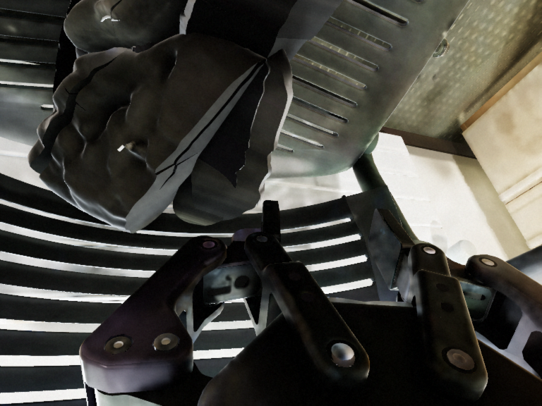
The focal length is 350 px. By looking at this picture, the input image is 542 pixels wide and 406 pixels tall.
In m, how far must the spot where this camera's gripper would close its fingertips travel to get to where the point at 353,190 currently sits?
0.634

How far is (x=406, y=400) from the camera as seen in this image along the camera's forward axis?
0.236 feet

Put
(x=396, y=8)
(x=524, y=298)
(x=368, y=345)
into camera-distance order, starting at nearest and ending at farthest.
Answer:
1. (x=368, y=345)
2. (x=524, y=298)
3. (x=396, y=8)

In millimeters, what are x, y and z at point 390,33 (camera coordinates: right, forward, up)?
(120, 350, 170)

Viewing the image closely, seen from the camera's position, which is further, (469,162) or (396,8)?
(469,162)

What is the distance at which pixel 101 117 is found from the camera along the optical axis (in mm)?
254

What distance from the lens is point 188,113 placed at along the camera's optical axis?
232mm

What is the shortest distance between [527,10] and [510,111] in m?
0.262

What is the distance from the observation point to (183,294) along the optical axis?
98 mm

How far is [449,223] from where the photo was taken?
1028 mm

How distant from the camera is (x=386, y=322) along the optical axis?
93mm

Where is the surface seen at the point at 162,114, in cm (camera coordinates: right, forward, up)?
(-7.3, 23.4, 5.9)

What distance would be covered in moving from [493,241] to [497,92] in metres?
0.454

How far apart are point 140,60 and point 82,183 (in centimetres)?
10.6

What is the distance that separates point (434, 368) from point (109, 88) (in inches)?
9.85

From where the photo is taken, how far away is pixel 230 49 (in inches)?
8.73

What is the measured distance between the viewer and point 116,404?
7.6cm

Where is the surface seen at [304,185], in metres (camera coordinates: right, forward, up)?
(0.071, 0.738, 0.037)

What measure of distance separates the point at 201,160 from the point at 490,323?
0.826 feet

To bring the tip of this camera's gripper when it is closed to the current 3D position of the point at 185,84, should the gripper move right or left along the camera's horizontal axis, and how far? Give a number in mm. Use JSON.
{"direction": "left", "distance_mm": 81}

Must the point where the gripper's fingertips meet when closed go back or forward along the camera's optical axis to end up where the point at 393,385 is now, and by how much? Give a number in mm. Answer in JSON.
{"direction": "back", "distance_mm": 100}

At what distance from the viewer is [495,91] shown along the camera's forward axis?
1066mm

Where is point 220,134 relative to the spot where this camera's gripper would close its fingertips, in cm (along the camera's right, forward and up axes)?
(-6.8, 11.4, 6.5)

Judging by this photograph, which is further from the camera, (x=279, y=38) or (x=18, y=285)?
(x=18, y=285)

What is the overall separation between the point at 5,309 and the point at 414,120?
1134mm

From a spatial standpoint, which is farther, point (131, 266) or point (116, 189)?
point (131, 266)

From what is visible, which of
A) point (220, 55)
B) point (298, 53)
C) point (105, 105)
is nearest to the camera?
point (220, 55)
